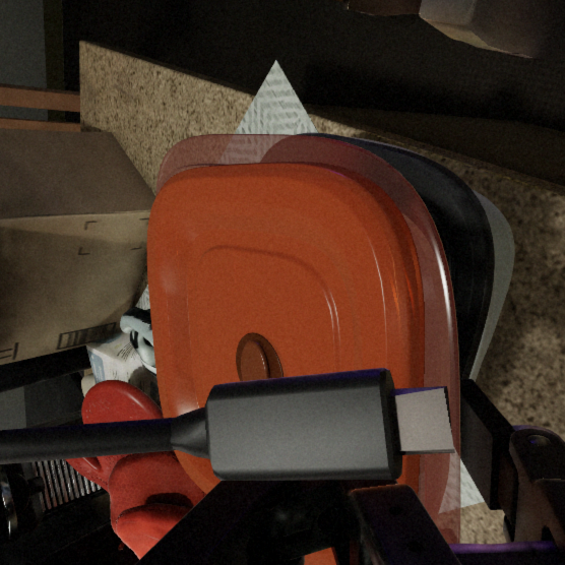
[request] which one closer to camera, pixel (404, 166) or pixel (44, 136)?
[a] pixel (44, 136) [b] pixel (404, 166)
[reply] b
[request] Identify whichever of pixel (535, 318) and pixel (339, 7) lies farther from the camera.
[a] pixel (535, 318) [b] pixel (339, 7)
[reply] b
[request] the depth at pixel (113, 426)?
[a] 16.3 cm [b] 7.6 cm
[reply] b
[request] Pixel (133, 58) vs pixel (103, 442): is the first one farther from the camera?
[a] Yes [b] No
[reply] a
[request] Can you measure pixel (103, 442) to pixel (44, 136)?
[a] 63.3 cm [b] 96.5 cm [c] 41.6 cm
[reply] a
